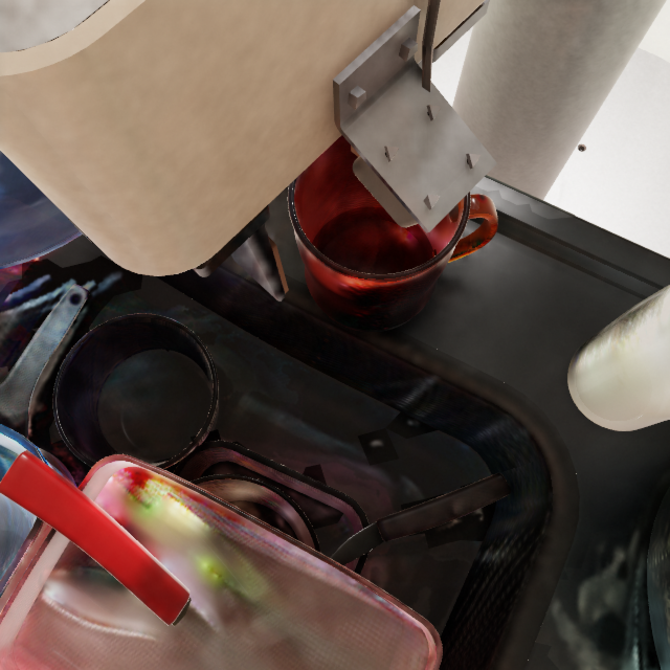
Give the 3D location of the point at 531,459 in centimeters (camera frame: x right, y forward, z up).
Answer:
(12.1, 40.7, -7.7)

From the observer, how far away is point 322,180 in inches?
14.39

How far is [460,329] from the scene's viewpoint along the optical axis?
0.411m

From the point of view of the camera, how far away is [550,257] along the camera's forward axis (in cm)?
42.4

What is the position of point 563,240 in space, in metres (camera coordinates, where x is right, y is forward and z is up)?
(0.145, 0.418, 0.060)

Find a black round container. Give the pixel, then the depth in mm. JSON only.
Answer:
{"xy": [74, 385], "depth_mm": 473}

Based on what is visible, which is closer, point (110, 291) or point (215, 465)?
point (215, 465)

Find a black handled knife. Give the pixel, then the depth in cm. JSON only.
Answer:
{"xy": [370, 537], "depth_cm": 43.7}

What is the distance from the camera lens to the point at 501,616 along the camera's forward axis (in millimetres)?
380

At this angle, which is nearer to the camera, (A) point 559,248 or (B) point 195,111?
(B) point 195,111

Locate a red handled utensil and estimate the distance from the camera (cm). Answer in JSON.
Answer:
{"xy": [149, 585], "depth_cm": 36.0}

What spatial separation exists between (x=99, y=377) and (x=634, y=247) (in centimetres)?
38.6

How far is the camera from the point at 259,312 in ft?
1.509

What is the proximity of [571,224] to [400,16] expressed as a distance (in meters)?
0.301

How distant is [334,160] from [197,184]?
0.231m

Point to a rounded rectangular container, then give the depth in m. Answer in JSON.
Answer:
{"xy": [278, 474], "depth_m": 0.460}

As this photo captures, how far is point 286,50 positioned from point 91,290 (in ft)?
1.450

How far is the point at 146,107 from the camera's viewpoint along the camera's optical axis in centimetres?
10.6

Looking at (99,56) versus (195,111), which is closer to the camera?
(99,56)

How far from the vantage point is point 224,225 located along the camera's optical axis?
15.9cm

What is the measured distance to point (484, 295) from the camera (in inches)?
16.41
